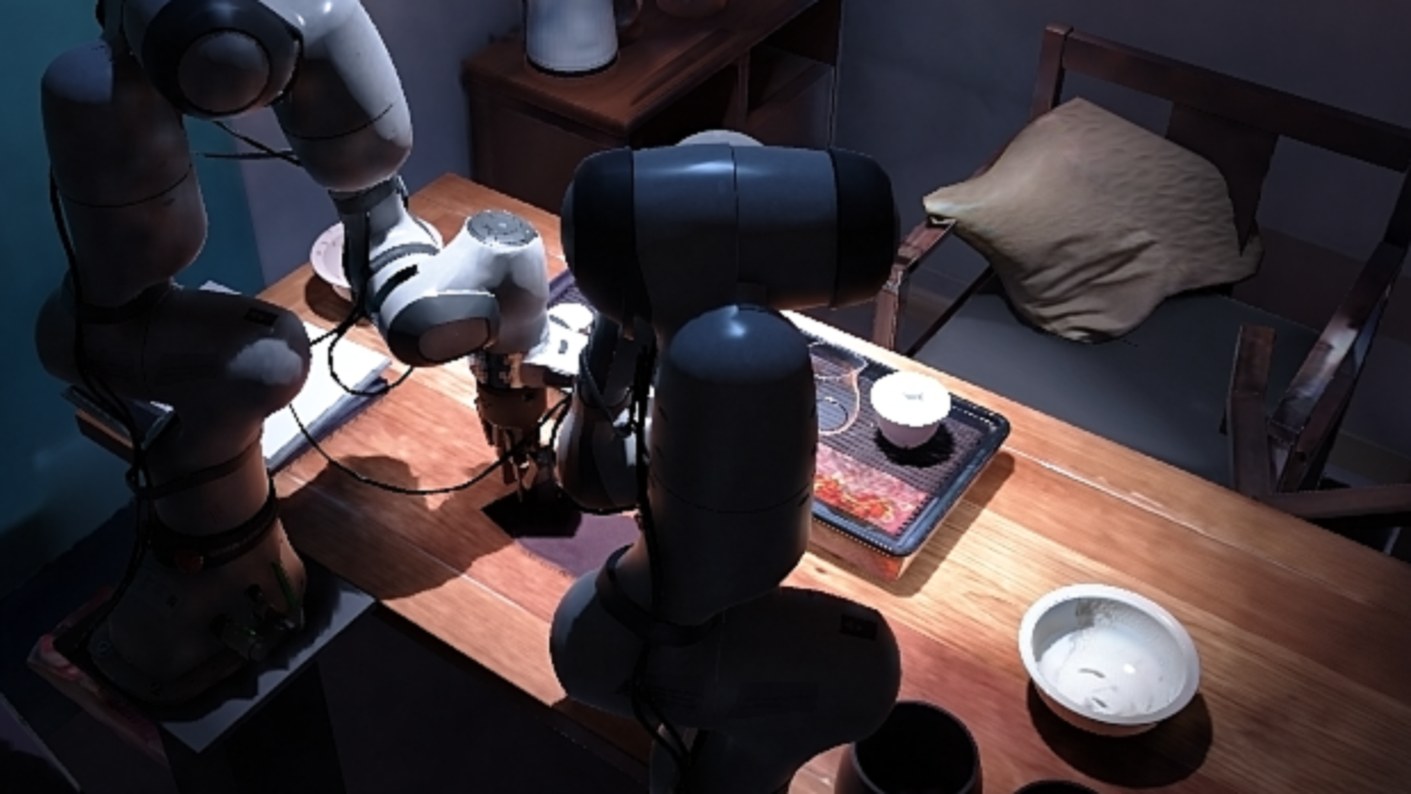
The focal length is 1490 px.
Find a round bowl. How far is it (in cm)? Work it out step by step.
Pixel: (1099, 678)
Endpoints: (1045, 595), (1167, 718)
Apparent size = √((1167 - 1045)² + (718 - 595)²) = 173 px
Physical size ≈ 16.8 cm
Distance from the camera = focal length × physical size / apparent size = 1490 × 16.8 / 173 = 144.7 cm
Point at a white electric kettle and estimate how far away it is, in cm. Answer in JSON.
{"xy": [584, 17], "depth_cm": 233.3}
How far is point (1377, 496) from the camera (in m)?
1.749
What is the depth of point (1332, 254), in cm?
252.7
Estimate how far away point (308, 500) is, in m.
1.688
